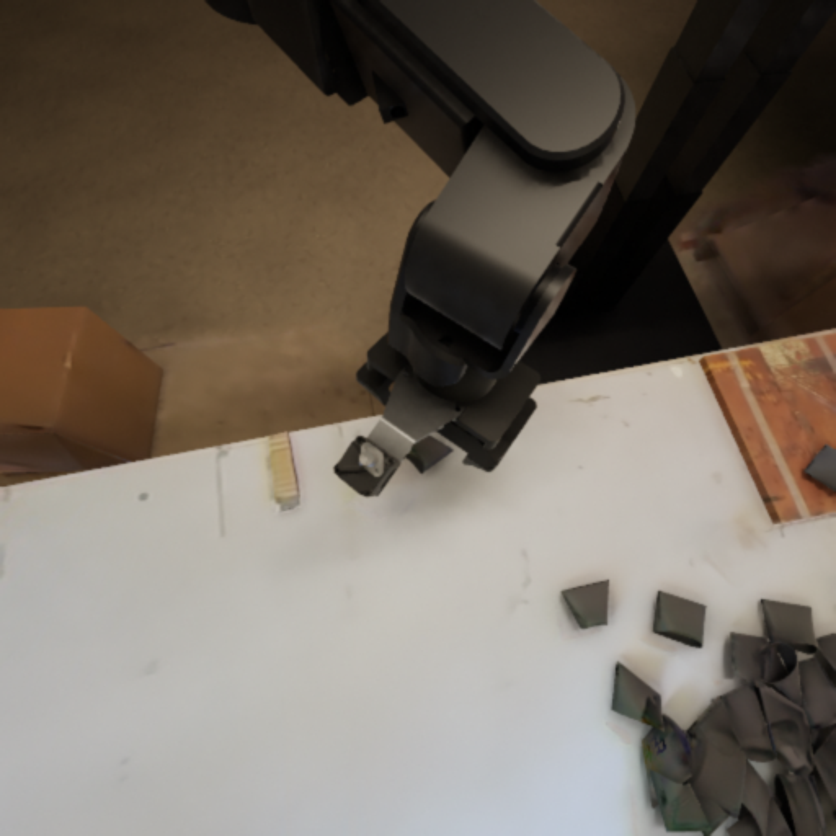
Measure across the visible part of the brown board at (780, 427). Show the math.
Physical size ≈ 18.8 cm
Opposite edges: (766, 344), (797, 520)
Apparent size = √((797 - 766)² + (520 - 344)²) = 179 px
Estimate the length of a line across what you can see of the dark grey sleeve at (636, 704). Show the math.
Physical size ≈ 3.0 cm
Opposite edges: (631, 718), (645, 682)
Apparent size = √((645 - 631)² + (718 - 682)²) = 39 px
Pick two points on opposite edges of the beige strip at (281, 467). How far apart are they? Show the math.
Physical size ≈ 7.6 cm
Opposite edges: (276, 434), (289, 509)
Apparent size = √((289 - 276)² + (509 - 434)²) = 76 px
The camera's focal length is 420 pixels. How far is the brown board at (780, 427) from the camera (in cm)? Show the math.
Depth = focal length × physical size / apparent size = 420 × 18.8 / 179 = 44.1 cm
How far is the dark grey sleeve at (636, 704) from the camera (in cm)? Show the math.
Depth = focal length × physical size / apparent size = 420 × 3.0 / 39 = 32.3 cm
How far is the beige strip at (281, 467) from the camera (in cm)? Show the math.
Depth = focal length × physical size / apparent size = 420 × 7.6 / 76 = 42.0 cm
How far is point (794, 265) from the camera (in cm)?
137.4
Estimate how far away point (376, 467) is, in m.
0.22
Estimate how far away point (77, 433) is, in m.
0.92
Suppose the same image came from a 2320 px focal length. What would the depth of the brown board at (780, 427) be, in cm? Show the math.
Depth = focal length × physical size / apparent size = 2320 × 18.8 / 179 = 243.7 cm
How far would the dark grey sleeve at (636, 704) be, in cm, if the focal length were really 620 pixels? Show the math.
Depth = focal length × physical size / apparent size = 620 × 3.0 / 39 = 47.7 cm
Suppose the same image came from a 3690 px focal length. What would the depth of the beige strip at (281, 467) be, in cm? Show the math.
Depth = focal length × physical size / apparent size = 3690 × 7.6 / 76 = 369.0 cm
